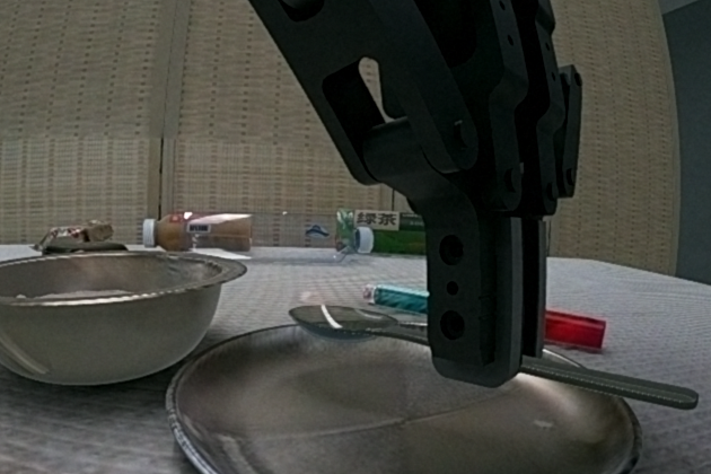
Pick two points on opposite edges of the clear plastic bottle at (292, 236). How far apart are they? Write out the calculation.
True size: about 21.3 cm
Edge pixels: (179, 235), (359, 238)
Apparent size = sqrt((359 - 179)^2 + (238 - 235)^2) = 180 px
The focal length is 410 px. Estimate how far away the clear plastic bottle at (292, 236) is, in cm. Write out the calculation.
Distance from the camera = focal length * true size / apparent size = 410 * 21.3 / 180 = 48.5 cm
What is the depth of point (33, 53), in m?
0.634
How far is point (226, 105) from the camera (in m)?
0.755
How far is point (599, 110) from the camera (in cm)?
85.8
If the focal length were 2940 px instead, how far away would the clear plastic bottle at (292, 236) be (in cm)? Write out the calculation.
Distance from the camera = focal length * true size / apparent size = 2940 * 21.3 / 180 = 347.9 cm
